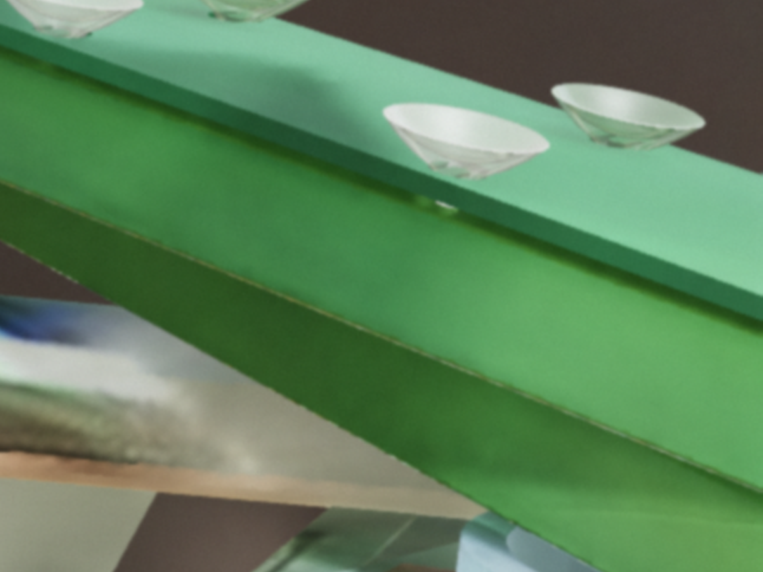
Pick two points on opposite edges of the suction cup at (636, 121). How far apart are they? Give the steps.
Real size ~ 3.6 cm
Edge pixels: (560, 106), (691, 133)
Size in pixels = sqrt((691 - 560)**2 + (133 - 106)**2) = 134 px
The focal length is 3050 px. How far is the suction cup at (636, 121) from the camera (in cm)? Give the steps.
Depth = focal length * real size / size in pixels = 3050 * 3.6 / 134 = 81.9 cm
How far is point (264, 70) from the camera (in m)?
0.847
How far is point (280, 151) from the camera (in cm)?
79.9
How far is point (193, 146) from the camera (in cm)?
81.3
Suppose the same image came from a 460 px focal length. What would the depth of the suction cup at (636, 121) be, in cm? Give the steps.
Depth = focal length * real size / size in pixels = 460 * 3.6 / 134 = 12.4 cm
